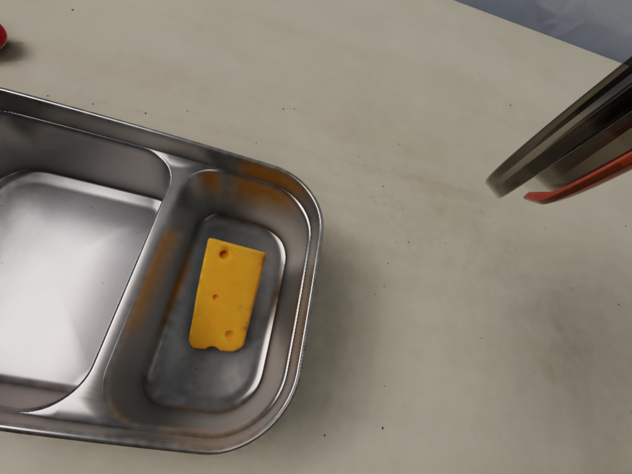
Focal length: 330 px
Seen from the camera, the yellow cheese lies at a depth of 0.203 m.
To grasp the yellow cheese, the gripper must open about 0.034 m.
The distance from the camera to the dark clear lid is 0.051 m.
